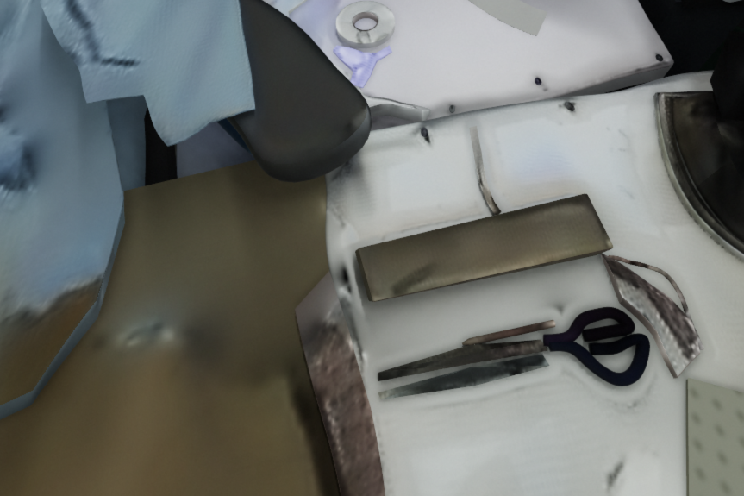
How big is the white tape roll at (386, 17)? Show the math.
Real size ~ 9.1 cm
Edges: (336, 24), (394, 24)
Size in the image = 394 - 336 = 58 px
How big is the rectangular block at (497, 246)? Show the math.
Real size ~ 26.9 cm
Edges: (362, 279), (600, 221)
Size in the image = sqrt((600 - 362)**2 + (279 - 221)**2) = 245 px
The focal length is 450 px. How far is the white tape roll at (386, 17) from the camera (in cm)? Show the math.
Distance = focal length * real size / size in the image = 450 * 9.1 / 58 = 70.6 cm
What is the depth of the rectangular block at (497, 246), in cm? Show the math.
Distance = focal length * real size / size in the image = 450 * 26.9 / 245 = 49.4 cm
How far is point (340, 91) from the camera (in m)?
0.473
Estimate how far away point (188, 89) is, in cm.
47.6
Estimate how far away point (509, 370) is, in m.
0.477
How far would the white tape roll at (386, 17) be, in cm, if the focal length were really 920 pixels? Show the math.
Distance = focal length * real size / size in the image = 920 * 9.1 / 58 = 144.3 cm
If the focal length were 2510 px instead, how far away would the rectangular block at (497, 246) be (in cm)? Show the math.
Distance = focal length * real size / size in the image = 2510 * 26.9 / 245 = 275.6 cm
